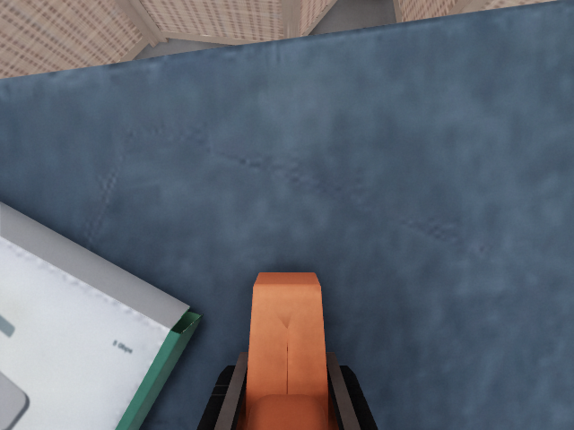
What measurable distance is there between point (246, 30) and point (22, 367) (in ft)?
3.17

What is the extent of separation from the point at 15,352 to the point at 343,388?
0.14 m

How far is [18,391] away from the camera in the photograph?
3.66 inches

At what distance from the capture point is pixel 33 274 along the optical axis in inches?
3.58

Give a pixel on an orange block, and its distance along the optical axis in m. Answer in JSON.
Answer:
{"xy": [294, 352], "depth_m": 0.083}

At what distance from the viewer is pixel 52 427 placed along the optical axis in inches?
3.69

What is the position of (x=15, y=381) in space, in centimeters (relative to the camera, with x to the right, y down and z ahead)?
(-12.2, 7.5, 9.3)

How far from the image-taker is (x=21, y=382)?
0.09 meters

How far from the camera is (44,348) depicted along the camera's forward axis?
92mm

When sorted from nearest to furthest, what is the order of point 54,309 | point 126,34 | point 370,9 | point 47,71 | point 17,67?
point 54,309
point 17,67
point 47,71
point 126,34
point 370,9

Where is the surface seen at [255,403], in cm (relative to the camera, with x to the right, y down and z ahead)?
(-1.2, 7.0, 7.6)

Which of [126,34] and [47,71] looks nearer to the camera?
[47,71]

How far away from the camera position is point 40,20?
56.2 centimetres

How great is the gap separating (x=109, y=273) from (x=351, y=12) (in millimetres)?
1151

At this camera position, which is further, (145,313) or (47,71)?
(47,71)

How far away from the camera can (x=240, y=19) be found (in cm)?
68.8

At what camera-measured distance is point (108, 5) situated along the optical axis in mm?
638

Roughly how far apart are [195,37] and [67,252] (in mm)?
999
